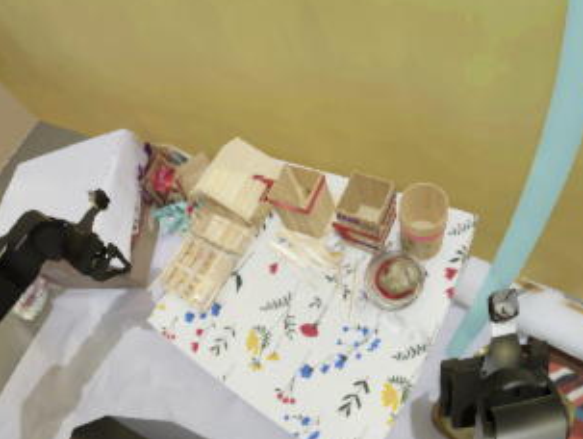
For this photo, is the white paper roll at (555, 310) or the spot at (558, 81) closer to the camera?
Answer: spot at (558, 81)
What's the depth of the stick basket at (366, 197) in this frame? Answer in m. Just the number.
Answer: 0.617
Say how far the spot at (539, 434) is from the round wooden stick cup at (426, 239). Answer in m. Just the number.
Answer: 0.326
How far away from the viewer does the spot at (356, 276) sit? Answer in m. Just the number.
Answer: 0.597
